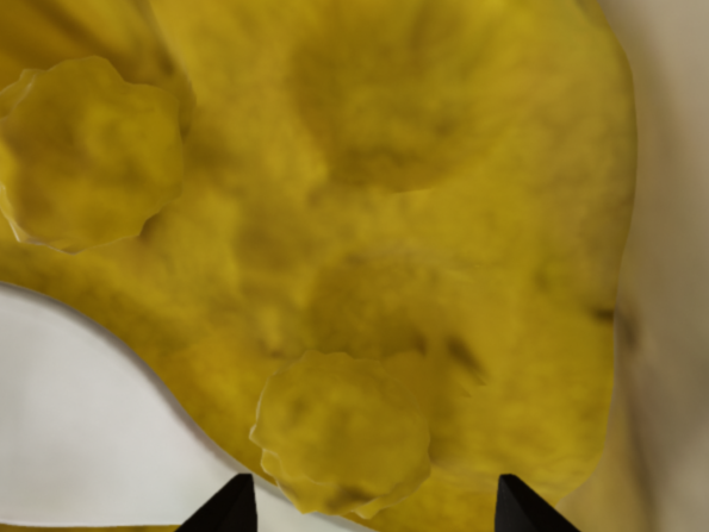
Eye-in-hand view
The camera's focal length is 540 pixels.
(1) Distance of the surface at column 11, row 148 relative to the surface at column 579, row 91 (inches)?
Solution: 4.2
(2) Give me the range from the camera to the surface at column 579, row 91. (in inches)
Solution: 3.7
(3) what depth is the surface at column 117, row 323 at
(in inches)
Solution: 5.6
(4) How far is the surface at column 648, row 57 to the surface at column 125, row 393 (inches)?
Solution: 5.4
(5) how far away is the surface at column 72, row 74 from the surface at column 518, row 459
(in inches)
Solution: 5.2
